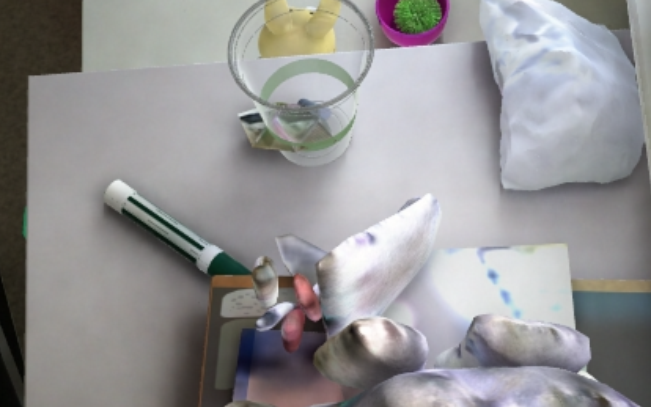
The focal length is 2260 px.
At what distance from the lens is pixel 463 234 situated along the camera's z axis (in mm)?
1495

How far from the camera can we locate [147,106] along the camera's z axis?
1559 mm

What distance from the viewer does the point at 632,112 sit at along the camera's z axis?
1514 millimetres

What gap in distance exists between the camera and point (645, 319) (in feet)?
4.590

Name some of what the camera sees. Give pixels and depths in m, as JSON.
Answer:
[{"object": "clear cup", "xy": [323, 49], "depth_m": 1.507}]

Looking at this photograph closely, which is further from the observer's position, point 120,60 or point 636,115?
point 120,60

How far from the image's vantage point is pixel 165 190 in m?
1.526

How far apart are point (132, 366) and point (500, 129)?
11.60 inches

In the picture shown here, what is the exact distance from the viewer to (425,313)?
140.1cm

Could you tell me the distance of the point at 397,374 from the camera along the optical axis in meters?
1.271

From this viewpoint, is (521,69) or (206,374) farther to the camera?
(521,69)

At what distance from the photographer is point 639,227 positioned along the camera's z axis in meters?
1.489

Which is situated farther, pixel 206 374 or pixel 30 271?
pixel 30 271

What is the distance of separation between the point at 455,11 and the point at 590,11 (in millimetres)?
108

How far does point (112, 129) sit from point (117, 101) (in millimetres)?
23

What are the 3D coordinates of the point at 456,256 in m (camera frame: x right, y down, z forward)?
(0.082, 0.033, 1.418)

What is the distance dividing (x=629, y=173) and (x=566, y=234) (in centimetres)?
6.2

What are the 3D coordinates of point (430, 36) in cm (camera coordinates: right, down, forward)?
(8.3, -13.2, 178.9)
